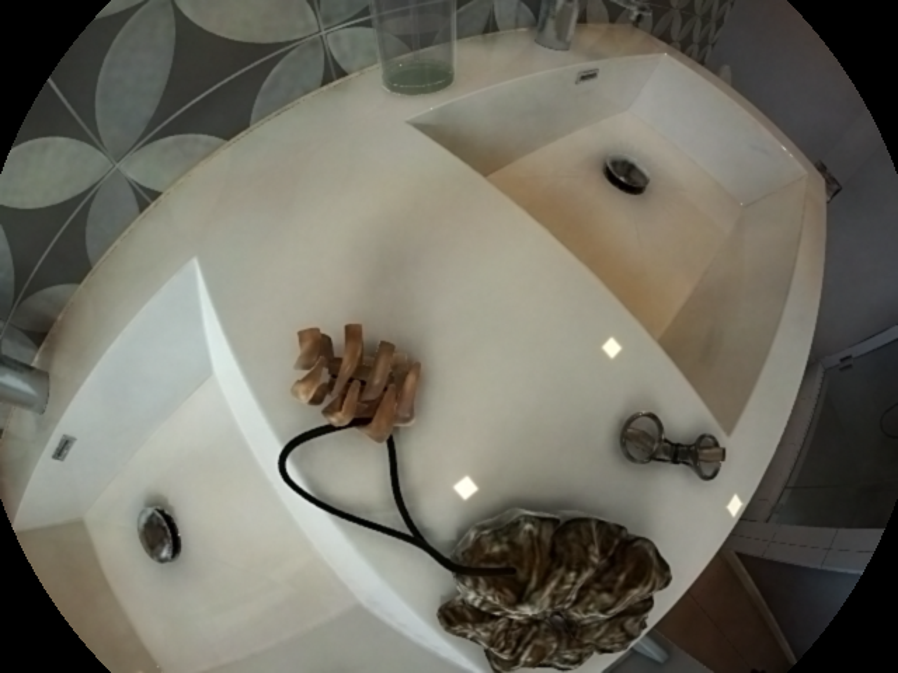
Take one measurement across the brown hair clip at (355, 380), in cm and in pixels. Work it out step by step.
True size: about 3.6 cm
Opposite edges: (351, 419), (361, 327)
Size in pixels = sqrt((361 - 351)^2 + (419 - 327)^2) = 93 px
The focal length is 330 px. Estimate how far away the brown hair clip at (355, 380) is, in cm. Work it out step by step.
Depth = focal length * true size / size in pixels = 330 * 3.6 / 93 = 12.8 cm
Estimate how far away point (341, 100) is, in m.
0.244
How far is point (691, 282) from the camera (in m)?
0.315
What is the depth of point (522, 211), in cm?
19.3
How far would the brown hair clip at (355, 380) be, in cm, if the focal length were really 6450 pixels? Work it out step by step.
Depth = focal length * true size / size in pixels = 6450 * 3.6 / 93 = 249.7 cm
